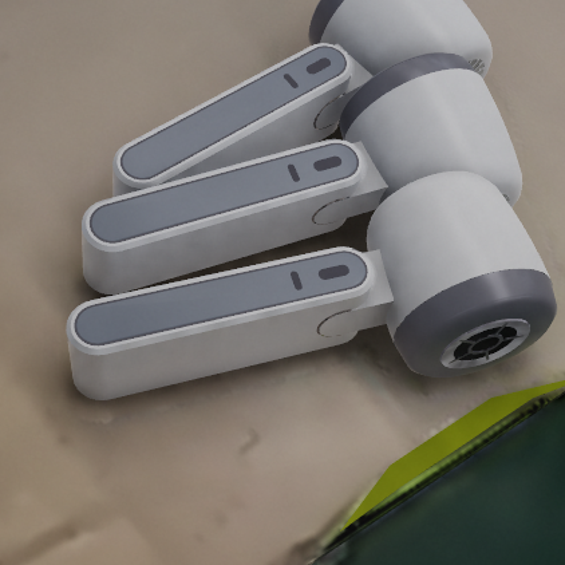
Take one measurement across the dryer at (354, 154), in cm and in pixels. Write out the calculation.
True size ≈ 15.8 cm
Opposite edges: (83, 215), (503, 122)
Apparent size = √((503 - 83)² + (215 - 122)²) = 430 px
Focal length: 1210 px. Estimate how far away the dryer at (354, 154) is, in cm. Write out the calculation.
Distance from the camera = focal length · true size / apparent size = 1210 · 15.8 / 430 = 44.5 cm
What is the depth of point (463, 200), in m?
0.423
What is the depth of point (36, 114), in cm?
47.8
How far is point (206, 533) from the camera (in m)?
0.401
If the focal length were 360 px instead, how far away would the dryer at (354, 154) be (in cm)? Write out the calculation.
Distance from the camera = focal length · true size / apparent size = 360 · 15.8 / 430 = 13.2 cm
